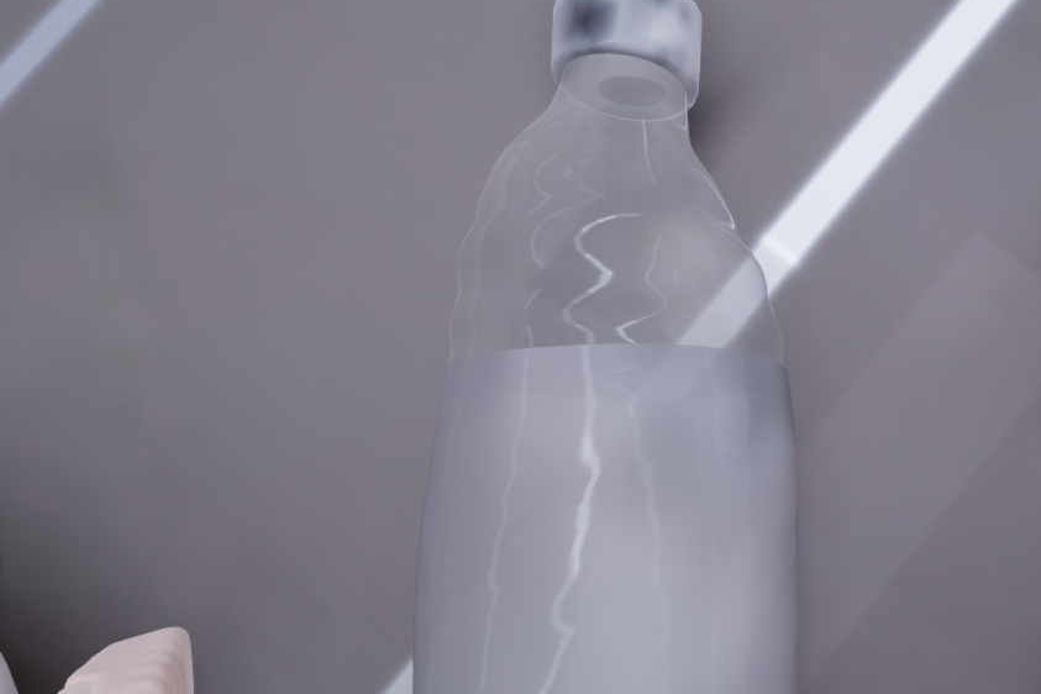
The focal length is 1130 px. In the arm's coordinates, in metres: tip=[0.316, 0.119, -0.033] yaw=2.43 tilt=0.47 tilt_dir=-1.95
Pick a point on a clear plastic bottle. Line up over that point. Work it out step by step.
Clear plastic bottle: pixel (604, 250)
Going straight down, the gripper lands at: (664, 634)
Error right in the image ≈ -0.001 m
Error up in the image ≈ 0.062 m
Image right, in the arm's axes = (cos(yaw), sin(yaw)) = (cos(2.43), sin(2.43)) = (-0.757, 0.653)
Image up, in the arm's axes = (-sin(yaw), cos(yaw)) = (-0.653, -0.757)
Move = error right × image right + error up × image up = -0.001 × (-0.757, 0.653) + 0.062 × (-0.653, -0.757) = (-0.040, -0.048) m
New position = tip + move = (0.316, 0.119) + (-0.040, -0.048) = (0.276, 0.071) m
Distance to move = √((-0.040)² + (-0.048)²) = 0.062 m
Lined up before moving (within 0.02 m)? 0.062 ≥ 0.02, so no
